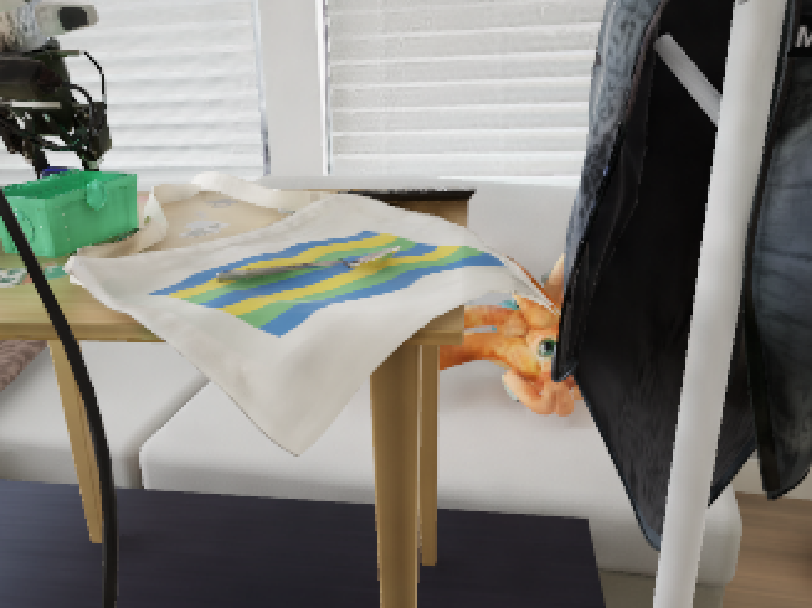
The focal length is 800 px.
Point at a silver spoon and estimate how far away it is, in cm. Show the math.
Pixel: (368, 259)
Opposite edges: (218, 280), (391, 255)
Span in pixels = sqrt((391 - 218)^2 + (280 - 255)^2) = 175 px
Real span: about 14.4 cm
Depth = focal length * real span / span in pixels = 800 * 14.4 / 175 = 65.8 cm
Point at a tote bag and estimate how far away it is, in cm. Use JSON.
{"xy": [304, 346], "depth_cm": 52.3}
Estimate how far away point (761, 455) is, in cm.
78.1
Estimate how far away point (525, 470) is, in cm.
135.2
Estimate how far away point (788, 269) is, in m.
0.71
